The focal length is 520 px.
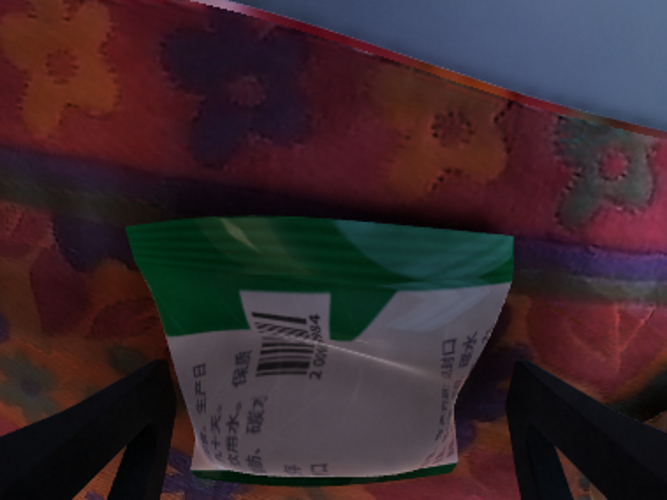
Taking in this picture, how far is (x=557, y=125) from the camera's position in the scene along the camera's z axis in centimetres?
9.5

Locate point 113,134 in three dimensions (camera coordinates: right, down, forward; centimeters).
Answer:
(-4.4, -2.3, 9.7)

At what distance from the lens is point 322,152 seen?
9.8 centimetres

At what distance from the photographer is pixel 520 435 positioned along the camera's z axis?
0.10 m

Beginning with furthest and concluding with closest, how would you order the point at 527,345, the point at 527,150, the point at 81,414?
the point at 527,345, the point at 527,150, the point at 81,414

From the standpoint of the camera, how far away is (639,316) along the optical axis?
4.60 inches

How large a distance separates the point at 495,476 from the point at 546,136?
0.10 metres

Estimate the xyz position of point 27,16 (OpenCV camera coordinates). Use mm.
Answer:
(-63, -47, 86)

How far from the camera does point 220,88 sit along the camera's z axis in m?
0.09

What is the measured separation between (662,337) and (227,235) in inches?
4.54

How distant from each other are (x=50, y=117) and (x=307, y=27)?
0.06 m

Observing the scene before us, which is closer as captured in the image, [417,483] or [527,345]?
[527,345]

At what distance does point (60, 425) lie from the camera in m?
0.07

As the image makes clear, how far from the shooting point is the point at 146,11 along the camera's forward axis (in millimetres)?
87

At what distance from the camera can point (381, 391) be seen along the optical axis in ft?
0.33

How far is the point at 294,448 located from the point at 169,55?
0.272 feet

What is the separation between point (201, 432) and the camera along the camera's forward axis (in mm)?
101

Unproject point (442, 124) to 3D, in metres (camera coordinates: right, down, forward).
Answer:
(0.021, -0.024, 0.095)

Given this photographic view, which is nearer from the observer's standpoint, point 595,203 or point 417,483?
point 595,203

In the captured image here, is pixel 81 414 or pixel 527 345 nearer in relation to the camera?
pixel 81 414

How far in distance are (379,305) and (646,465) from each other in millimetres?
49

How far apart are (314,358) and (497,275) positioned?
0.04 metres

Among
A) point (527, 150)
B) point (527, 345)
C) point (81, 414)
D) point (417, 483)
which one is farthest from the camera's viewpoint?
point (417, 483)
